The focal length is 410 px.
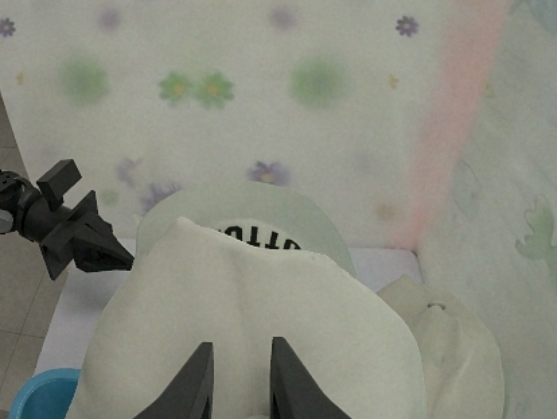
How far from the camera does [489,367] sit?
0.26 m

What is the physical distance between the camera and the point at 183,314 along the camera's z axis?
12.7cm

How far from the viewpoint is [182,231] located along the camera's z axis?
133 mm

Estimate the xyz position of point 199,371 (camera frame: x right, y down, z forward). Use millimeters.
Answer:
(-17, 36, 86)

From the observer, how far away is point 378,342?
13.3 centimetres

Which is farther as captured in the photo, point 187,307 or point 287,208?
point 287,208

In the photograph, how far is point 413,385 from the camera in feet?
0.45

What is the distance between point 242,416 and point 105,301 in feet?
1.73

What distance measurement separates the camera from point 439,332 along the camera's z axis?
0.28 meters

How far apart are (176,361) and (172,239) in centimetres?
4.1

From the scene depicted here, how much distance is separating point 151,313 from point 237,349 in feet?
0.10

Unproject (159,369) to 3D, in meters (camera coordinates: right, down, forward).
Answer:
(-0.037, 0.052, 0.121)

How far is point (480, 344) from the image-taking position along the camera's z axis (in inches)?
10.38

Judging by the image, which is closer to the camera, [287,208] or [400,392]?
[400,392]

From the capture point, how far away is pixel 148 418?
2.51 inches

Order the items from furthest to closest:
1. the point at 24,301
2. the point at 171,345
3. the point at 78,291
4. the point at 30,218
the point at 24,301, the point at 78,291, the point at 30,218, the point at 171,345

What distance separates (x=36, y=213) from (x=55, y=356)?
0.703ft

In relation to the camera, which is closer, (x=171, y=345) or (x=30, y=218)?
(x=171, y=345)

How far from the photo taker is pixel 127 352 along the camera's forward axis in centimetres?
12.2

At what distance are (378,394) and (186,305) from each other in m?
0.07

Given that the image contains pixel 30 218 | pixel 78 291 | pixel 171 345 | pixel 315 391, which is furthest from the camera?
pixel 78 291

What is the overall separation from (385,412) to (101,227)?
39.3 cm

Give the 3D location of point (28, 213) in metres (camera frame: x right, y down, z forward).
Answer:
(-0.296, 0.004, 0.425)
